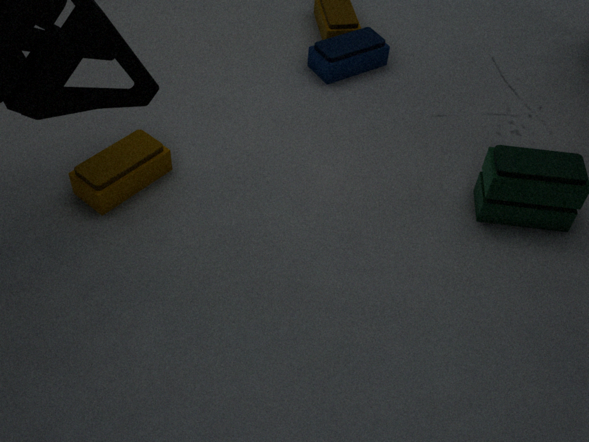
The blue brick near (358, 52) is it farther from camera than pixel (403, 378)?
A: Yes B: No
A
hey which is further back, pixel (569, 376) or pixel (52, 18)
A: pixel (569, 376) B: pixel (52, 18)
A
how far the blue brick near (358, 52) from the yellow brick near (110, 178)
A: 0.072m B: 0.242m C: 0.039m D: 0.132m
B
